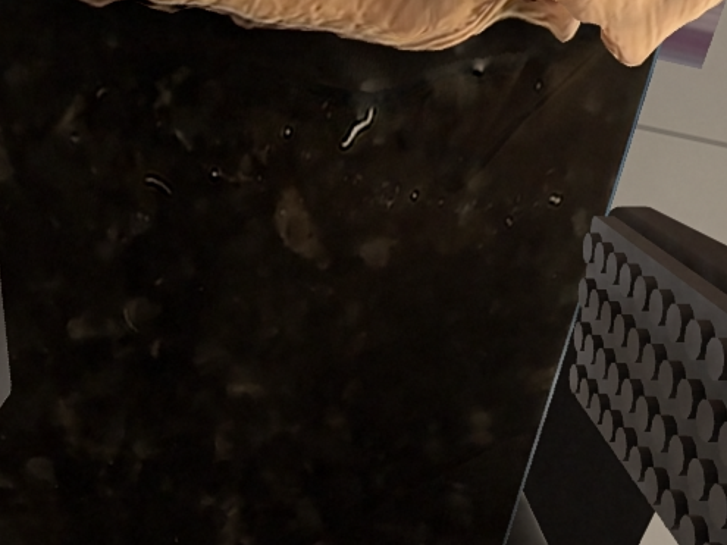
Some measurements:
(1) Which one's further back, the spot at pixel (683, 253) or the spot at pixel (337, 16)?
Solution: The spot at pixel (337, 16) sits farther back.
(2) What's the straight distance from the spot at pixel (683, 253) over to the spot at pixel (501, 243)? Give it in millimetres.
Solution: About 138 mm.
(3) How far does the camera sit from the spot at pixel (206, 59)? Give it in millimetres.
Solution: Roughly 209 mm from the viewpoint.
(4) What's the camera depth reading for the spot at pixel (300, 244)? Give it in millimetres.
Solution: Around 221 mm.
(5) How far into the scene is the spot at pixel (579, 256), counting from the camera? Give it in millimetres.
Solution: Approximately 226 mm.
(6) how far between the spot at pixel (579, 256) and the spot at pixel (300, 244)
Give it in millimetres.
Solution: Approximately 63 mm.
